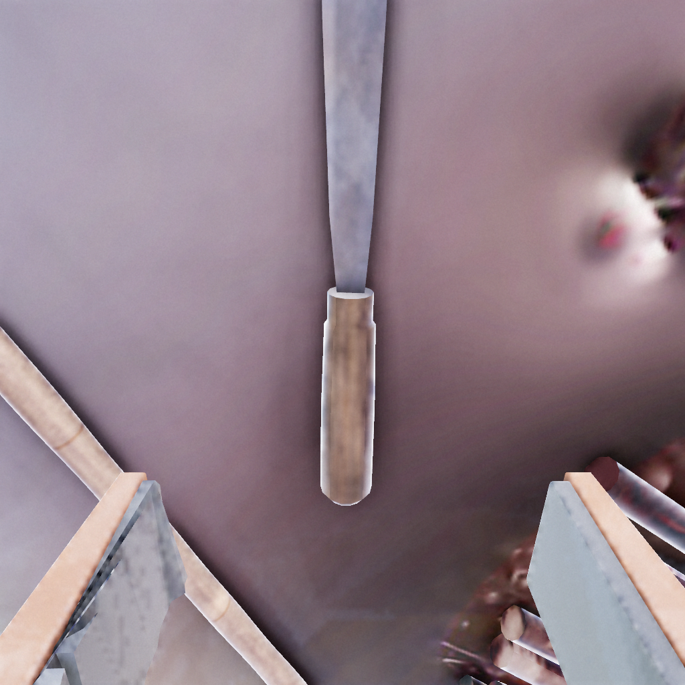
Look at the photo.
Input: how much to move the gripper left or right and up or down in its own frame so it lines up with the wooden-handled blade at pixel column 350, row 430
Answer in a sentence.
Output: To line the gripper up with the wooden-handled blade at pixel column 350, row 430 in its own frame, it should move 0.2 centimetres right and 7.4 centimetres down.
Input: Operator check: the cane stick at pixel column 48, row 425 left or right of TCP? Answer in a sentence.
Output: The answer is left.
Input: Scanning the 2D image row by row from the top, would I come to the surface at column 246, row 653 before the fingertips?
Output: No.
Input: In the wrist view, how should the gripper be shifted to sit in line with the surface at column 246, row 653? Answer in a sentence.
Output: Translate 7.0 centimetres left and 27.2 centimetres down.
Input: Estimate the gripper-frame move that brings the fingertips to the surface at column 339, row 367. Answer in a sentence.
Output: In the end effector's own frame, reaching the surface at column 339, row 367 takes a move of 0.4 centimetres left, 4.0 centimetres down and 13.7 centimetres forward.
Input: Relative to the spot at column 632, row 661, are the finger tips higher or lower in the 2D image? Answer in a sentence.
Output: In the 2D image, the finger tips appear higher than the spot at column 632, row 661.
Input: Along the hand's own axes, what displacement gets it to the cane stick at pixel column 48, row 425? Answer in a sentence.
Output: The fingertips will meet the cane stick at pixel column 48, row 425 after a gripper-frame move of 15.7 centimetres left, 7.9 centimetres down and 14.4 centimetres forward.
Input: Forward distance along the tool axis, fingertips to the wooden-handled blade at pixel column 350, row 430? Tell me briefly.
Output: Around 13.3 centimetres to go.
